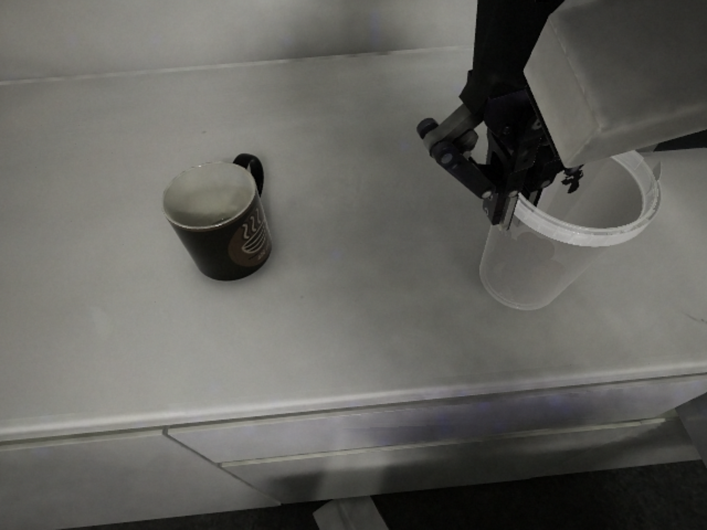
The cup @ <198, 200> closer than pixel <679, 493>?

yes

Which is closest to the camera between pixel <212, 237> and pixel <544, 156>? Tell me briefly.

Looks like pixel <544, 156>.

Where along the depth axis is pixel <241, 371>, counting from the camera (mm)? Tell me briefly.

Approximately 383 millimeters.

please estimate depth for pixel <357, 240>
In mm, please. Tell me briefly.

Estimated at 469 millimeters.

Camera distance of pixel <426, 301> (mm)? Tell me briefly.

That's 420 millimeters.

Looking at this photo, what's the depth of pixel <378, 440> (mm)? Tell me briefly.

Maybe 520 millimeters.

